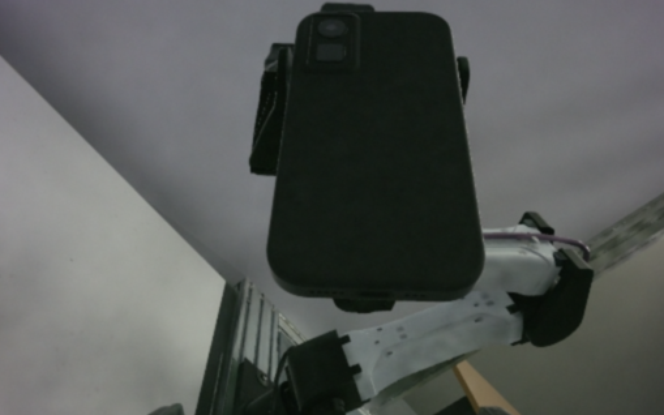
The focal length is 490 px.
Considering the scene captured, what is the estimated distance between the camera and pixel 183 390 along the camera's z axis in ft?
1.761

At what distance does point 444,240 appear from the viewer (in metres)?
0.169

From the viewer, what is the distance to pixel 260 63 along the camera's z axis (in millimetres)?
714

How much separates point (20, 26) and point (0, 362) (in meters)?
0.499

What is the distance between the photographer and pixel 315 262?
16.5cm

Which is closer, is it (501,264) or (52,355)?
(52,355)

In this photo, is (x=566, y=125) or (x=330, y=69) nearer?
(x=330, y=69)

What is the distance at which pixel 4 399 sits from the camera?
0.362 m

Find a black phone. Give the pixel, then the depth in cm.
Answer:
(384, 163), 18.9 cm

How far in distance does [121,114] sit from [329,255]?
2.156ft

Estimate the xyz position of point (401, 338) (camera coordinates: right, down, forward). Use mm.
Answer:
(75, 142, 533)

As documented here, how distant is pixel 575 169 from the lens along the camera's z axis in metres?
0.815

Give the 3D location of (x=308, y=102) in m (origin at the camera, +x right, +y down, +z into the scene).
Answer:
(-0.010, -0.045, 0.208)

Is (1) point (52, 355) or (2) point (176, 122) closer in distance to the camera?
(1) point (52, 355)

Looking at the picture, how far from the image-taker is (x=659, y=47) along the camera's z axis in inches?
29.51

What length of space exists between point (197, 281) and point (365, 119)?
56.7 centimetres

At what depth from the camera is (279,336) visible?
2.677ft
